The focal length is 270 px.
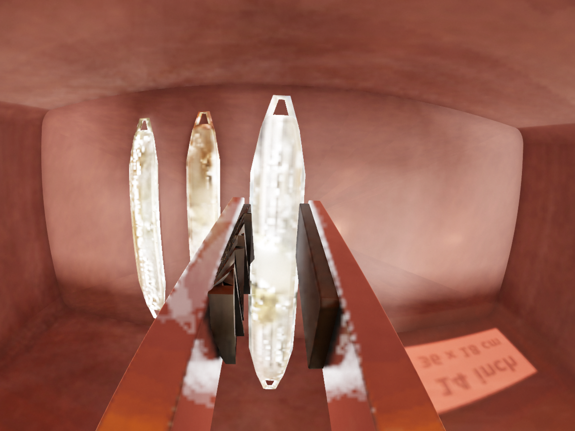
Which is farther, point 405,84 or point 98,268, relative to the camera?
point 98,268

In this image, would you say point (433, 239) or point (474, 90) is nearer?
point (474, 90)

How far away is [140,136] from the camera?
0.398ft

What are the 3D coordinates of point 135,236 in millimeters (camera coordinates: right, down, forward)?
(-85, 12, 132)

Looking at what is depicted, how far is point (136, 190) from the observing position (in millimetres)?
127

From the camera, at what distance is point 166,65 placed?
0.091 metres

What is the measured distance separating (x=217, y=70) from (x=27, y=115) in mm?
135

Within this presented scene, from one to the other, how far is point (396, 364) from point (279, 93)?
128 millimetres

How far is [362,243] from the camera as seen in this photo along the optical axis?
0.468ft

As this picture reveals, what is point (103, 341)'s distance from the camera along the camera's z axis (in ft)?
0.410

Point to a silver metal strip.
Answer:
(266, 188)

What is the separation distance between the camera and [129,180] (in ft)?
0.417

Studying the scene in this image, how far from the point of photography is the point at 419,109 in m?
0.128

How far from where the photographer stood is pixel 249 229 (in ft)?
0.227

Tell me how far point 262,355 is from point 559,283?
18.3 cm

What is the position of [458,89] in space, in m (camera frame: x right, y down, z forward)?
(0.080, -0.059, 0.097)

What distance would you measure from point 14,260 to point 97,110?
110 millimetres

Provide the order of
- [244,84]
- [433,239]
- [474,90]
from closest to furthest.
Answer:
1. [474,90]
2. [244,84]
3. [433,239]
